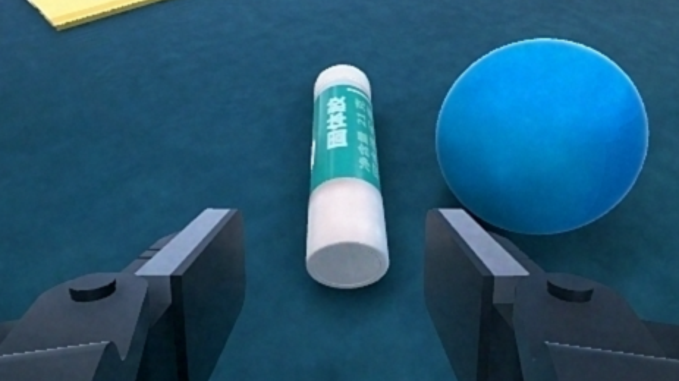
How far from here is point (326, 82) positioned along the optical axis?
0.625 ft

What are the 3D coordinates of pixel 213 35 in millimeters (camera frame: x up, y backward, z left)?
(89, -260, 72)

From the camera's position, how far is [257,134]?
7.95 inches

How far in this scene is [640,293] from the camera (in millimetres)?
152

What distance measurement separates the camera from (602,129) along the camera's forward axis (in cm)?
12.3

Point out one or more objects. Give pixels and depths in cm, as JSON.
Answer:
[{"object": "blue ball", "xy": [549, 164], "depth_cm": 12.5}, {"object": "glue stick", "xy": [348, 148], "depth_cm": 15.9}]

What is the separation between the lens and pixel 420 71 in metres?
0.24

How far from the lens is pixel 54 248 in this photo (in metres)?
0.16

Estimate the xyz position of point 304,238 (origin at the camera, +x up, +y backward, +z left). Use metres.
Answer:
(-0.016, -0.164, 0.012)

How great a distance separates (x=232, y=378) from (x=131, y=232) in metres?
0.07

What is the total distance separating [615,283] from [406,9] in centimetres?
20.5

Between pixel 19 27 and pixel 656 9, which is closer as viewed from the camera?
pixel 19 27

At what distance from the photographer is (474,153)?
13.6cm

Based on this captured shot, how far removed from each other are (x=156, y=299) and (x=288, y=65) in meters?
0.20

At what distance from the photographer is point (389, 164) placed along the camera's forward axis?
0.625 feet

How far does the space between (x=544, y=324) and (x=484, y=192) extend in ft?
0.31

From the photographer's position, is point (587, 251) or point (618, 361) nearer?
point (618, 361)

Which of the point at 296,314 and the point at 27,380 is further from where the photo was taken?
the point at 296,314
